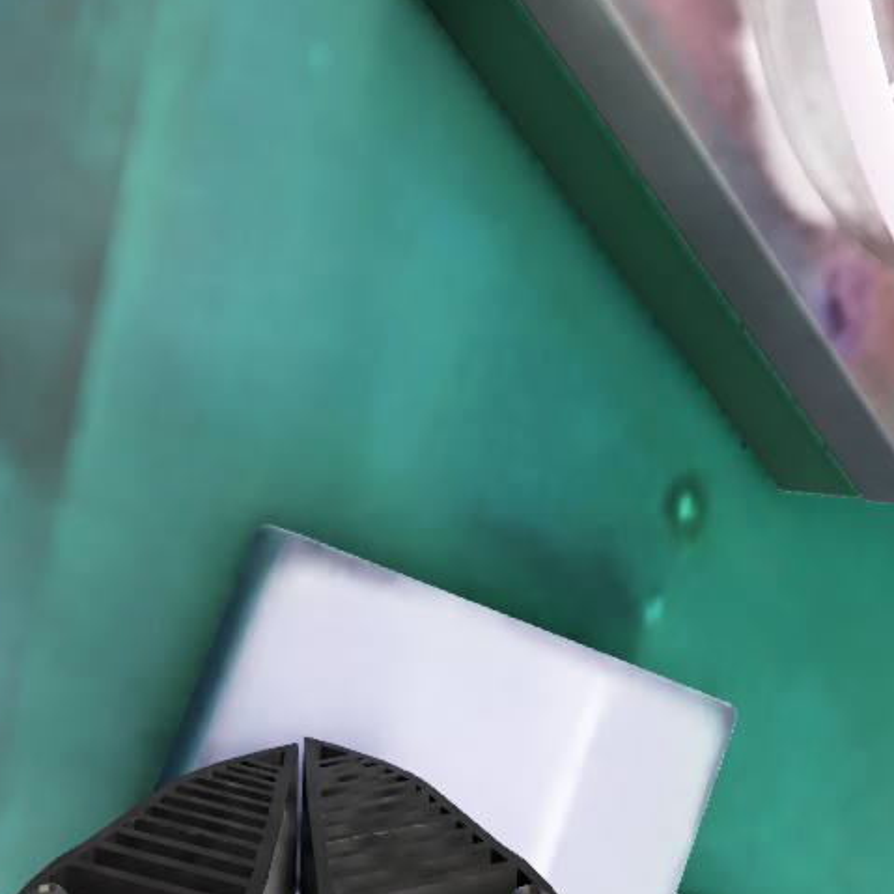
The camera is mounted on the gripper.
Which way should you move, and how far in each direction, so you point directly at the spot at (307, 209)? In inches, please. Roughly is fine. Positive means right and up.
+0, +4
How much approach distance remains between the fingertips and the spot at (307, 209)? In inches, please. Roughly is fine.
1
